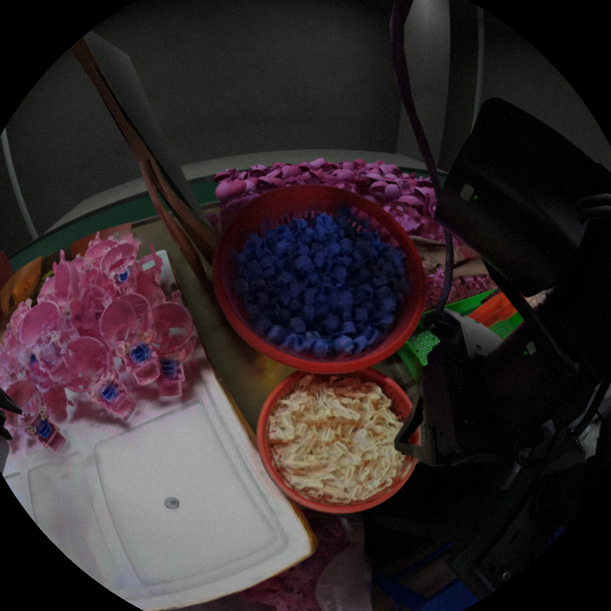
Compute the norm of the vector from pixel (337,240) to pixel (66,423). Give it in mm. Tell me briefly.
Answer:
Roughly 403 mm.
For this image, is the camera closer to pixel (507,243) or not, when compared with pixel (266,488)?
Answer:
Yes
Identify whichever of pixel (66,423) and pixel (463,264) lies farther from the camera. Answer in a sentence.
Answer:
Pixel (463,264) is the farther one.
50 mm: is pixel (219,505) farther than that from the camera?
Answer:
Yes
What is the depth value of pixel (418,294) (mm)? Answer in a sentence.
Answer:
The camera is 239 mm from pixel (418,294).
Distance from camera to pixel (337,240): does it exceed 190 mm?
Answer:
Yes
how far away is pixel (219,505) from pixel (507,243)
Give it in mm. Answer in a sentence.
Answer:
I'd say 238 mm.
